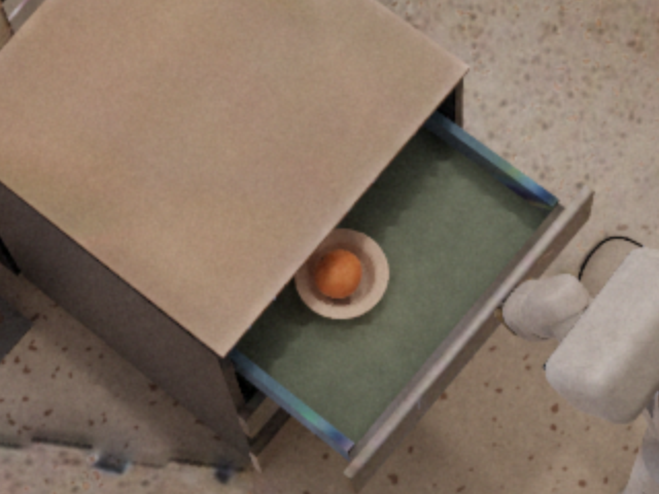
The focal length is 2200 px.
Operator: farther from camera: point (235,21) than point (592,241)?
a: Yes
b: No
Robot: b
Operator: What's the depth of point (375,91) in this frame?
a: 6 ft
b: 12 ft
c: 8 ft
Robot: b
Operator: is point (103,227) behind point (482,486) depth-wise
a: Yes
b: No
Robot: b
